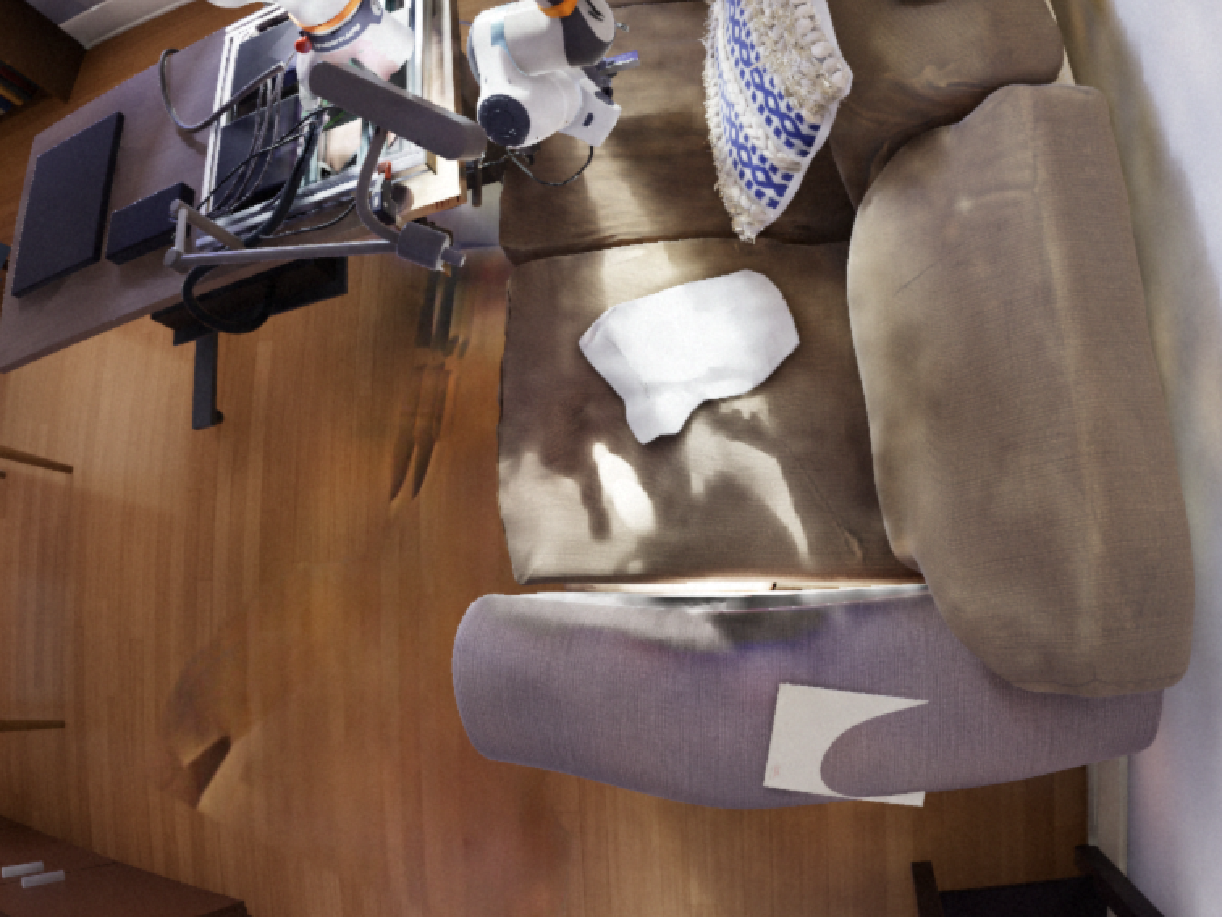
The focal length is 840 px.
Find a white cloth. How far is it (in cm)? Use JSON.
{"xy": [707, 358], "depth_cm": 129.2}
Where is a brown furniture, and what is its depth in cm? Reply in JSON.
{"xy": [1009, 267], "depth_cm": 84.7}
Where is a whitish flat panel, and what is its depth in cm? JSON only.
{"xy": [812, 722], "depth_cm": 90.9}
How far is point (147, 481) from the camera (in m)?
2.137
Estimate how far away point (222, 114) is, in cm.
132.4
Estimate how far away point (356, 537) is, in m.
1.907
